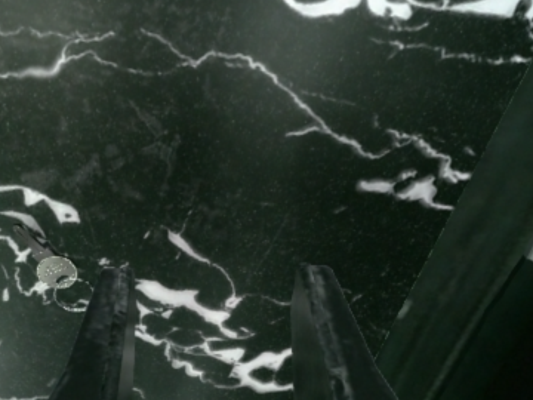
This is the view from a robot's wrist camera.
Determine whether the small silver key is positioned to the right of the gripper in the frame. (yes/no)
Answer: no
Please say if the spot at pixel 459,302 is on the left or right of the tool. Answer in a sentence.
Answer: I'd say right.
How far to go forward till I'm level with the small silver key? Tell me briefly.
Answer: The small silver key: 88 millimetres.
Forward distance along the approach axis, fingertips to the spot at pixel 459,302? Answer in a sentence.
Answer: I'd say 92 millimetres.
